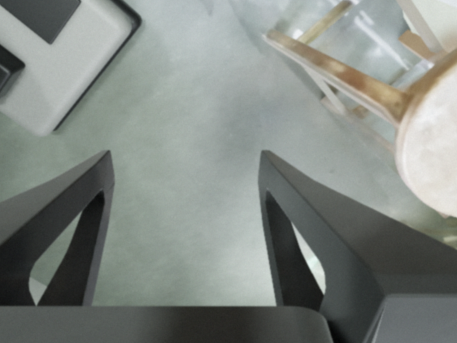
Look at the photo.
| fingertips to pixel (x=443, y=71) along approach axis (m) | 0.311 |
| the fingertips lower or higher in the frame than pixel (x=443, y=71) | lower |
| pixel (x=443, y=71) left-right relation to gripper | right |
